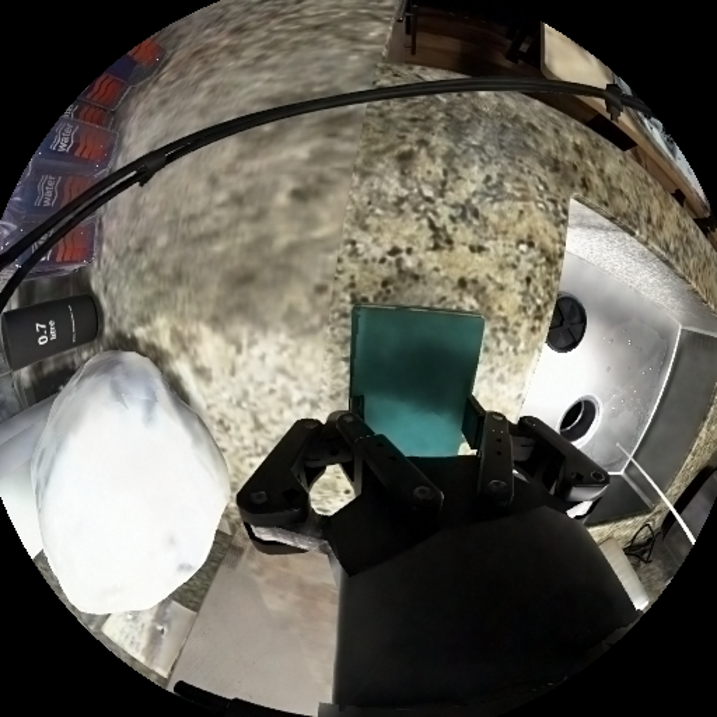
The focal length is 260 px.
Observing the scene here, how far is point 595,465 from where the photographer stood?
0.071m

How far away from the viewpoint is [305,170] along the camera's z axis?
17.2 cm

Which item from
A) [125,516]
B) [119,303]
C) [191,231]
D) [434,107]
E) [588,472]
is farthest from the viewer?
[119,303]

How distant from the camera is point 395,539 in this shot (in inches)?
2.37

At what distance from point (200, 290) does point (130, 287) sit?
122mm

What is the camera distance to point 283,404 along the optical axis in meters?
0.233

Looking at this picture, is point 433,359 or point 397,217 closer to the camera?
point 433,359

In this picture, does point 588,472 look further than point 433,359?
No

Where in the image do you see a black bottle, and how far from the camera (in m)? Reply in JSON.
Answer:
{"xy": [70, 318], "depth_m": 0.193}

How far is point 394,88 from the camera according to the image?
77 mm

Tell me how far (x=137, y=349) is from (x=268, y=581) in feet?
1.032

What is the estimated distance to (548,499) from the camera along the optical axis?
67 mm

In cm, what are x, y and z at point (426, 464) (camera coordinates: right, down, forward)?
(2.6, 4.0, 9.3)

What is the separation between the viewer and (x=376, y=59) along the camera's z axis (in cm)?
12.7

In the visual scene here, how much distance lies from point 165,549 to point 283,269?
261 millimetres

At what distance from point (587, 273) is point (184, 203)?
1.750 feet

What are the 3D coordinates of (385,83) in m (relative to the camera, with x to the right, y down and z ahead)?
(0.023, -0.236, 0.137)

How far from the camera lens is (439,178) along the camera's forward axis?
16.2 cm

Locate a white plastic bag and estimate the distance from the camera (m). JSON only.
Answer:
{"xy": [95, 455], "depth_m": 0.116}
